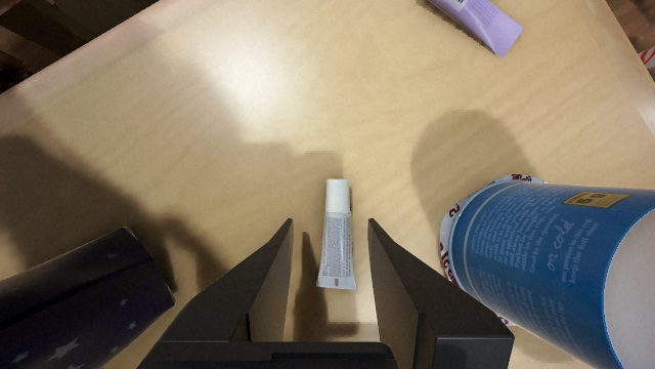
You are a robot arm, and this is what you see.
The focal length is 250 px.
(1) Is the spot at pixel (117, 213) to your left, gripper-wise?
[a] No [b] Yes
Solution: [b]
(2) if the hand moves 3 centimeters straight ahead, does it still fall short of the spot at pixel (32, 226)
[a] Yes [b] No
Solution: [b]
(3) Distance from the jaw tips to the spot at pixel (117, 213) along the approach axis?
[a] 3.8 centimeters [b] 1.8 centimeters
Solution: [b]
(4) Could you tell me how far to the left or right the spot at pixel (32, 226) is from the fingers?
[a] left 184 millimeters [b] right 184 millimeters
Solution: [a]
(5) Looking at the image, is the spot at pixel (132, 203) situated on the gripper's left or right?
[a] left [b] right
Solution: [a]
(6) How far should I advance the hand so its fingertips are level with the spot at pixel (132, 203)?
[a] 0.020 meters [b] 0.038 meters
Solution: [a]
